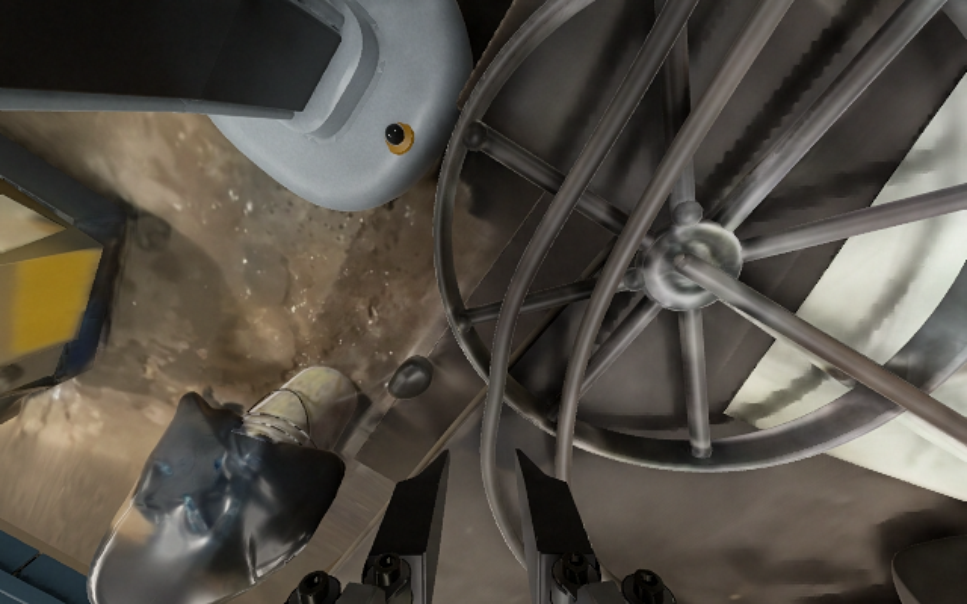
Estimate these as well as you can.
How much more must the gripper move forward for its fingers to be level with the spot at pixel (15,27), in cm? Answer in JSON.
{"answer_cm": 10}
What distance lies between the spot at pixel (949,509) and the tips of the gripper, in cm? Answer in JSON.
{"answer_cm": 20}
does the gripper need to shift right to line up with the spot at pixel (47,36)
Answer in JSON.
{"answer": false}
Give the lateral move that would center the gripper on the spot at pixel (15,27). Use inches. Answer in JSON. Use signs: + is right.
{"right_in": -12}
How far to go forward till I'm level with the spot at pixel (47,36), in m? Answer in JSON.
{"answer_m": 0.12}
